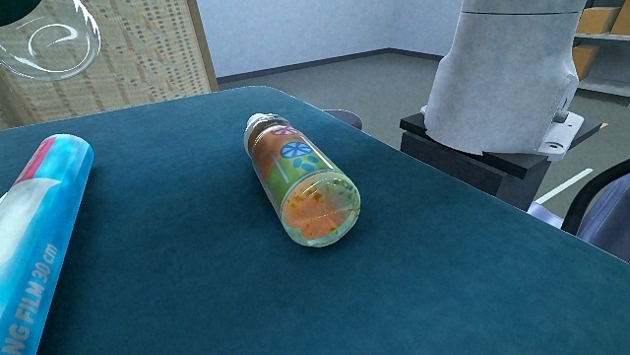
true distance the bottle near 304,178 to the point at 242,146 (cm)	20.8
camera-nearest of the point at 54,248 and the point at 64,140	point at 54,248
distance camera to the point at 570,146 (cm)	34.2
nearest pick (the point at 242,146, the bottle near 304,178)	bottle near 304,178
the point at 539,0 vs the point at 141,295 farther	point at 539,0
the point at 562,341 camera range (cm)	16.0
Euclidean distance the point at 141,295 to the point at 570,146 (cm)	46.6
